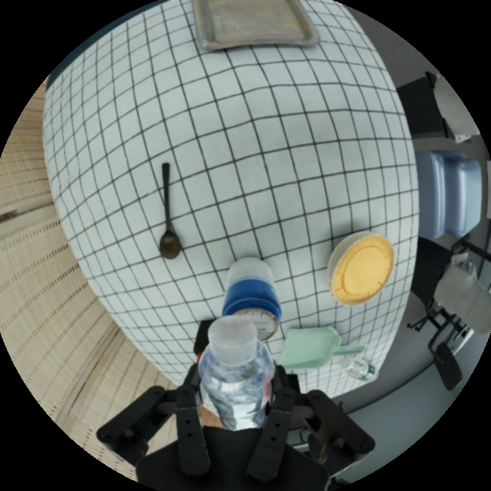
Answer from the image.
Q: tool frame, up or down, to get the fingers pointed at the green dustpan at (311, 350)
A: For pointing at the green dustpan at (311, 350), the required vertical shift in the end effector's frame is down.
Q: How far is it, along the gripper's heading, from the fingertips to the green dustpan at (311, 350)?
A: For the fingertips to be even with the green dustpan at (311, 350), the arm must advance 218 millimetres.
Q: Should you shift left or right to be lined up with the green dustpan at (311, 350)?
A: To line up with the green dustpan at (311, 350), the gripper must shift right.
